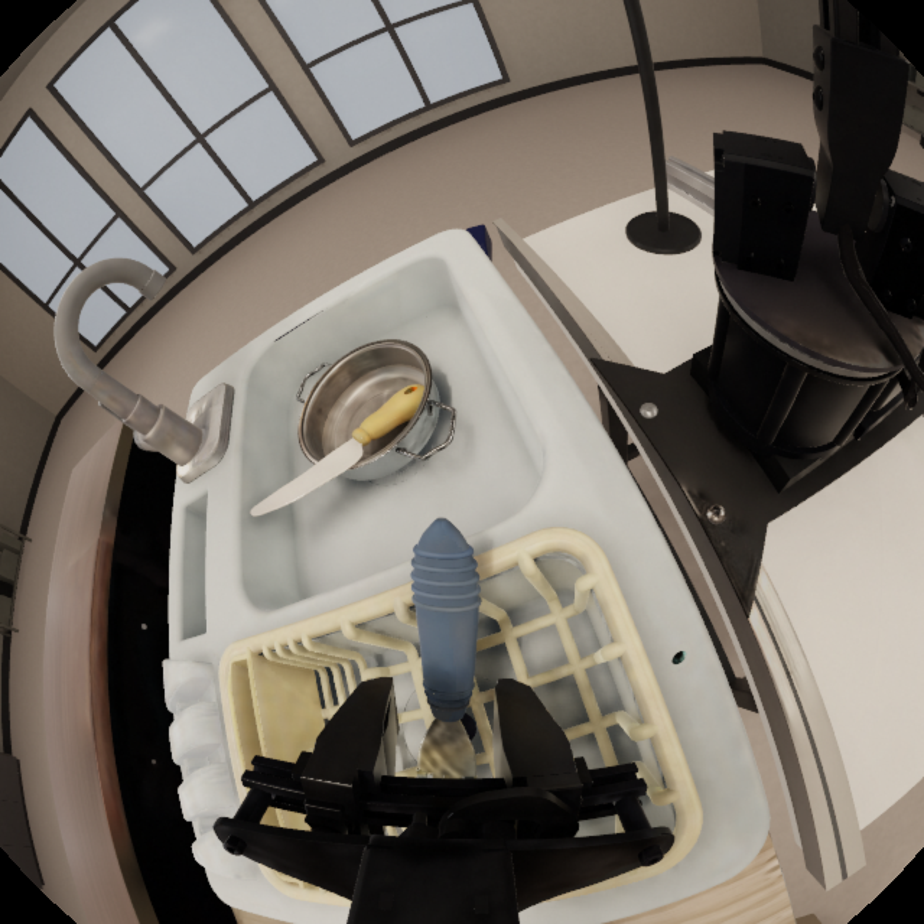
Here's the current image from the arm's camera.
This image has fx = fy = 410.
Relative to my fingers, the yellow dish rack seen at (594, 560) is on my right.
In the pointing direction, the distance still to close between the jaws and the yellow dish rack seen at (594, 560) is 1.4 centimetres.
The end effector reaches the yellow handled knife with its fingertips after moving 3.2 centimetres left, 10.6 centimetres up and 13.4 centimetres forward.
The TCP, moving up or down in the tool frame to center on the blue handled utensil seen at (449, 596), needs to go 3.8 centimetres up.
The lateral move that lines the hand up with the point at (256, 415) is 14.4 centimetres left.
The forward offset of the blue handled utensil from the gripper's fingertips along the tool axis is 0.9 centimetres.
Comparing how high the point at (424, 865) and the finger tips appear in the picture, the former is lower.
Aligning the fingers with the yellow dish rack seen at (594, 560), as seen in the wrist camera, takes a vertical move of 4.8 centimetres up.
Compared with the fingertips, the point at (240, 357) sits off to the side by 17.4 centimetres left.
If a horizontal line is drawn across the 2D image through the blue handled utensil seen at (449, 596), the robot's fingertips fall below it.
